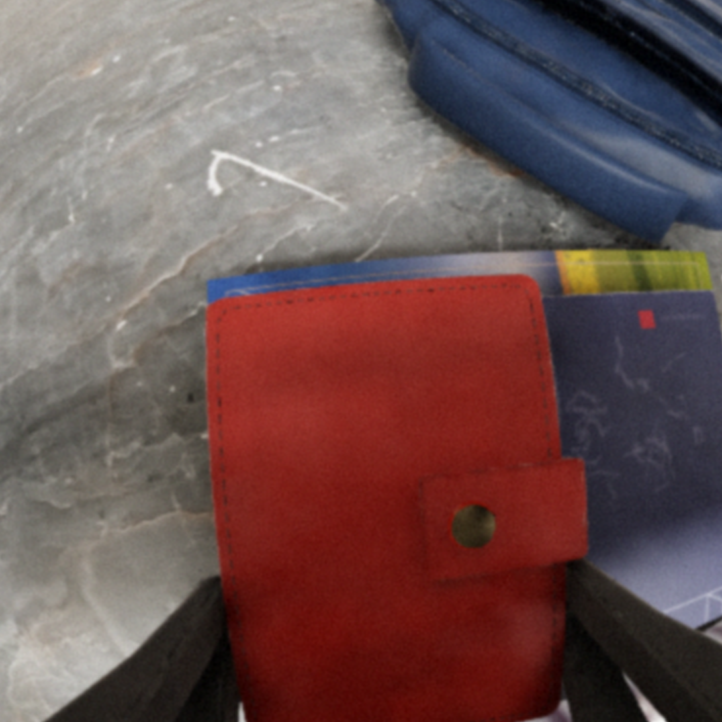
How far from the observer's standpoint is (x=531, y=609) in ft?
0.259

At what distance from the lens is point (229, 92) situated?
186 mm

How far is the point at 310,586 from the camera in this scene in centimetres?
8.2

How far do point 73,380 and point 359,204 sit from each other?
137 millimetres

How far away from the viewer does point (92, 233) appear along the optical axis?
0.562 feet

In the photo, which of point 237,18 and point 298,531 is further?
point 237,18

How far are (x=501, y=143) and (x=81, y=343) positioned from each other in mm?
187

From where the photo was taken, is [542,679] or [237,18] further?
[237,18]

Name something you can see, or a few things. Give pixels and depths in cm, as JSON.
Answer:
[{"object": "dark blue bag", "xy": [695, 108], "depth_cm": 14.3}, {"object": "red notebook", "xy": [380, 433], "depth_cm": 8.7}]

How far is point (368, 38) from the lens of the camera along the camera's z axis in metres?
0.193

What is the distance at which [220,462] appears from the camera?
0.288ft

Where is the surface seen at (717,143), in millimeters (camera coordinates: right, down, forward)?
(156, -99, 136)

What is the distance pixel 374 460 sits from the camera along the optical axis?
0.087 m

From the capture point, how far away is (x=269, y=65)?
189mm

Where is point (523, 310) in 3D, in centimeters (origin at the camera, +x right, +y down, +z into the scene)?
(3.5, -1.1, 9.1)

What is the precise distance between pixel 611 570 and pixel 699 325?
0.092 m

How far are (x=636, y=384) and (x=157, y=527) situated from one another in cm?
17.6

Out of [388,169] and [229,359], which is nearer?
[229,359]
